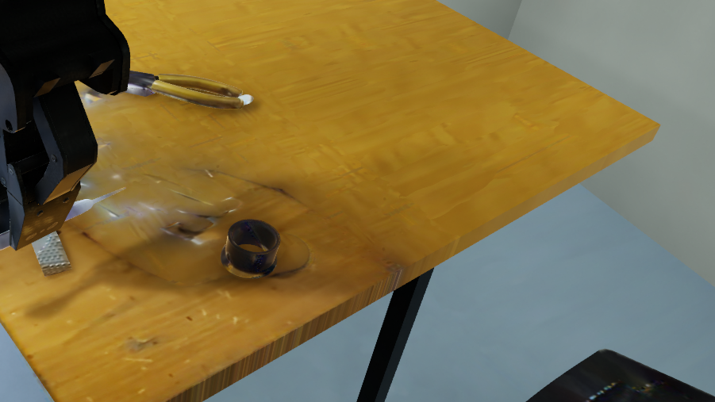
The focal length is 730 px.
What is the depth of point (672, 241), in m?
1.854
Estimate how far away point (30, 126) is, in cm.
33.2
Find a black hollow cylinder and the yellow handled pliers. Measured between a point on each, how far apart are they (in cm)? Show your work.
Black hollow cylinder: at (240, 268), depth ≈ 42.5 cm
Yellow handled pliers: at (138, 85), depth ≈ 55.8 cm
Offset in the image plane ≈ 14.8 cm
Depth offset = 55.8 − 42.5 = 13.3 cm
Total distance = √(offset in the image plane² + depth offset²) = √(14.8² + 13.3²) = 19.9 cm
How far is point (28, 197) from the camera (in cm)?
33.3
